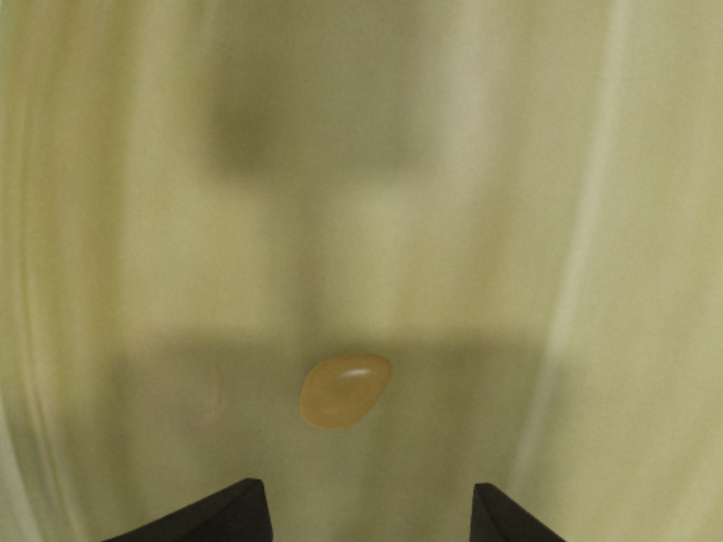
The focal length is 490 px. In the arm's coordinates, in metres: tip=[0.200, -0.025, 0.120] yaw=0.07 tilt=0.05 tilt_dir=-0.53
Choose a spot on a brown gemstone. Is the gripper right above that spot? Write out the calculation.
Brown gemstone: at (350, 396)
Spot straight below the gripper: (373, 431)
Offset right in the image: about -0.004 m
Offset up in the image: about 0.012 m
Image right, in the arm's axes = (cos(yaw), sin(yaw)) = (cos(0.07), sin(0.07)) = (0.998, 0.070)
Image up, in the arm's axes = (-sin(yaw), cos(yaw)) = (-0.070, 0.998)
Move = offset right * image right + offset up * image up = -0.004 * (0.998, 0.070) + 0.012 * (-0.070, 0.998) = (-0.005, 0.012) m
Target = tip + move = (0.200, -0.025) + (-0.005, 0.012) = (0.195, -0.013) m
Length of the move = sqrt((-0.005)^2 + 0.012^2) = 0.013 m
Lined up (within 0.02 m)? 0.013 < 0.02, so yes
